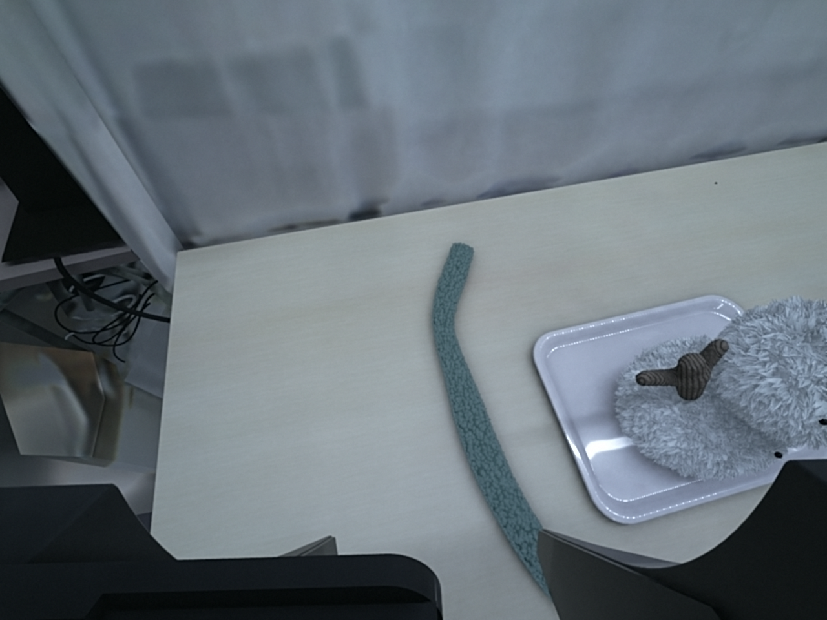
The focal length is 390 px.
shift to point the fingers at the point at 150,16 (m): left: 0.229 / up: 0.254
lateral correction for the plush snowman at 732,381 (m): right: 0.231
the point at 406,469 separation from fingertips (m): 0.253
the teal scarf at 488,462 distance along gripper axis (m): 0.196
the plush snowman offset from the gripper tips along pointing direction (m): 0.152
